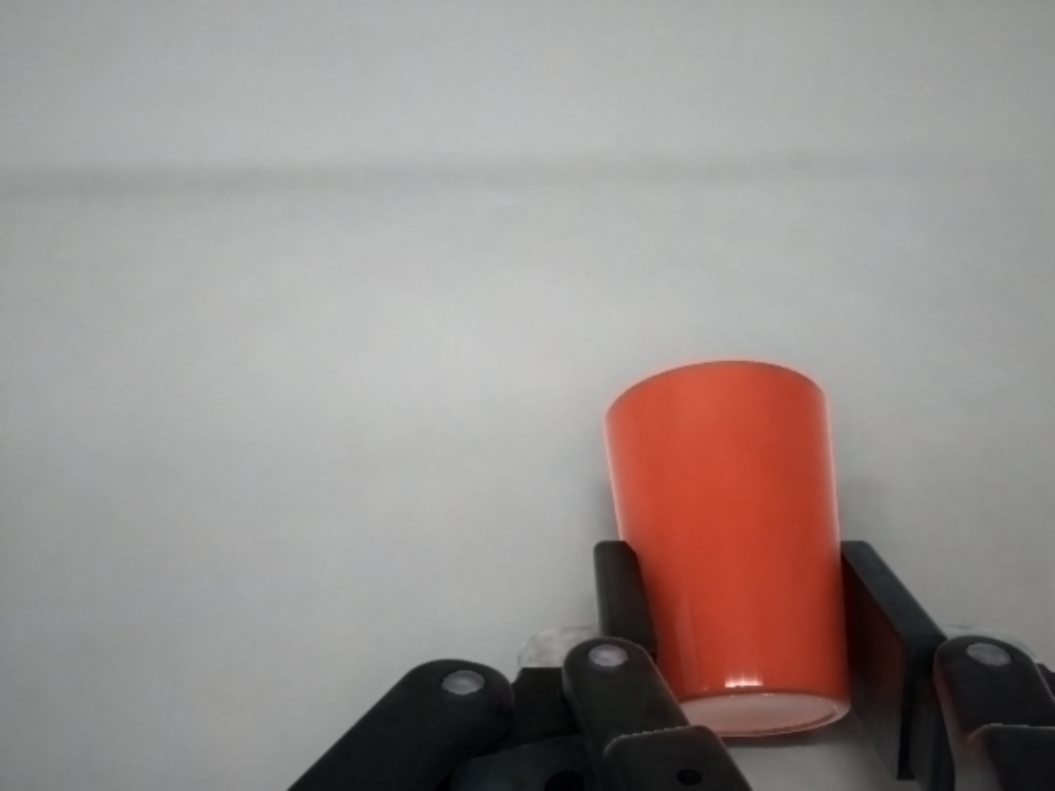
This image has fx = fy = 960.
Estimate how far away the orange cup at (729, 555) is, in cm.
15.8
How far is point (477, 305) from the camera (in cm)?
23.5
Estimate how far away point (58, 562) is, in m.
0.198
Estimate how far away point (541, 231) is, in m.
0.249
